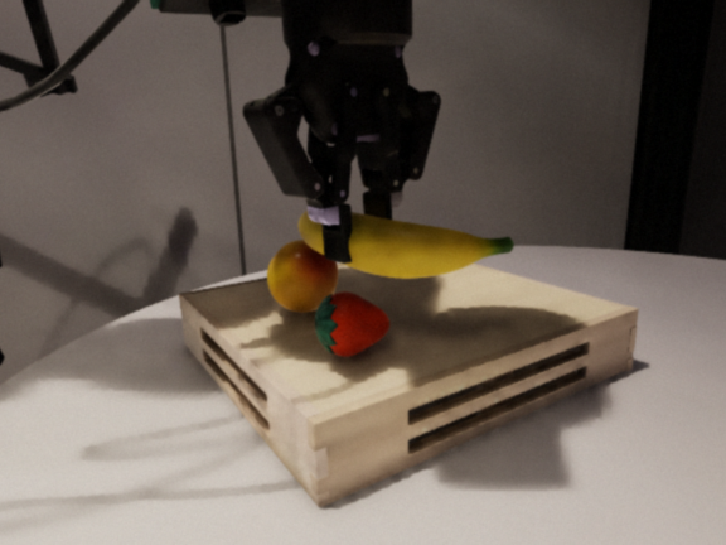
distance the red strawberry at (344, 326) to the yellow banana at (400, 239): 7.0 cm
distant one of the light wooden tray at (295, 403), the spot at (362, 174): the spot at (362, 174)
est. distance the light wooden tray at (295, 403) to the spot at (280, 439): 4.2 cm
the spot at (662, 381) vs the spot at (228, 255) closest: the spot at (662, 381)
